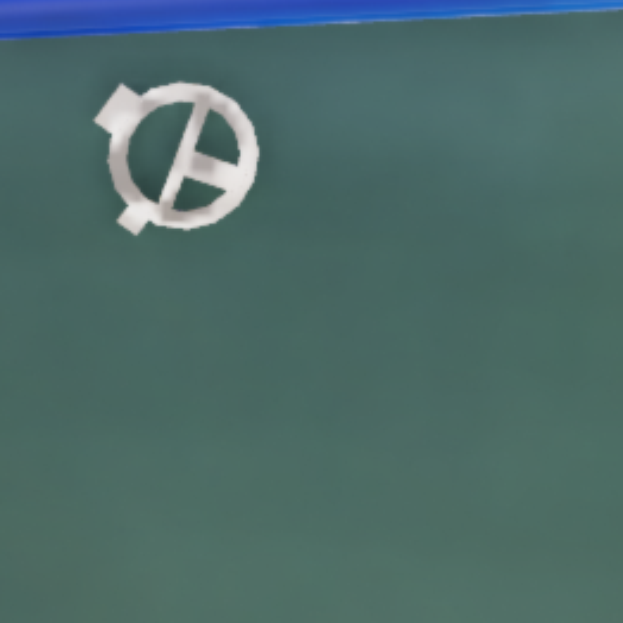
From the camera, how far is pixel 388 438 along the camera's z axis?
0.188 meters

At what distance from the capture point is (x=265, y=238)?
17.8 centimetres

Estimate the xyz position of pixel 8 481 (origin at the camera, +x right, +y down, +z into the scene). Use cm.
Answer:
(-3.6, 2.0, 18.5)

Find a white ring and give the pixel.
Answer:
(115, 117)

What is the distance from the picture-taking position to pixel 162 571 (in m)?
0.191

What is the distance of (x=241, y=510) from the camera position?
0.190 m

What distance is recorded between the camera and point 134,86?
0.560 feet

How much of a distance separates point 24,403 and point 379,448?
42 mm

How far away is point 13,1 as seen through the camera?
12.4 centimetres

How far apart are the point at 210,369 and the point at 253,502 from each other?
0.018 metres

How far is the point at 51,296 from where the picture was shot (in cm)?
17.8

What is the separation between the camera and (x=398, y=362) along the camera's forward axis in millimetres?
185

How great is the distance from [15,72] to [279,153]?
0.101 ft

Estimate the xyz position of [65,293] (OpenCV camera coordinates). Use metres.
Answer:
(-0.028, -0.002, 0.178)
